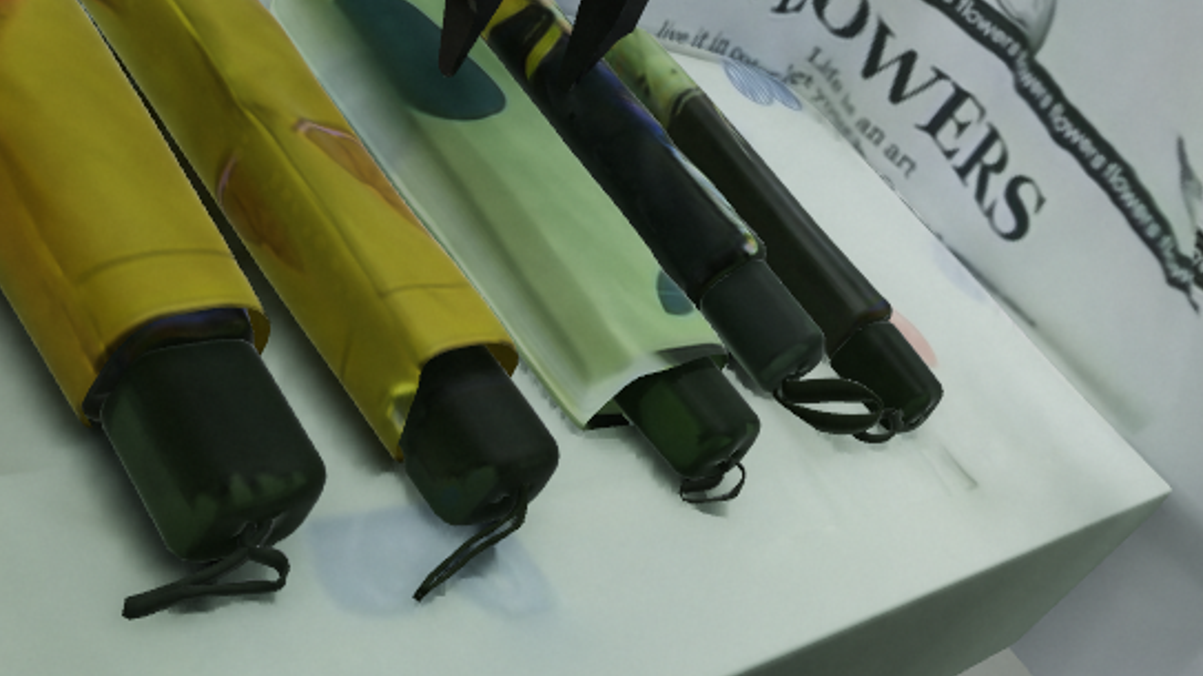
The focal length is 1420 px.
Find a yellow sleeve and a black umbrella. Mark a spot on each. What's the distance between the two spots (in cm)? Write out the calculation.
Yellow sleeve: pixel (131, 227), depth ≈ 36.0 cm
Black umbrella: pixel (696, 422), depth ≈ 49.3 cm
Offset in the image plane ≈ 15.2 cm
Depth offset = 49.3 - 36.0 = 13.3 cm
Distance = √(offset in the image plane² + depth offset²) = √(15.2² + 13.3²) = 20.2 cm
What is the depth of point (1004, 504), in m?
0.671
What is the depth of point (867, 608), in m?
0.523
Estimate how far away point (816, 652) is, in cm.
50.1
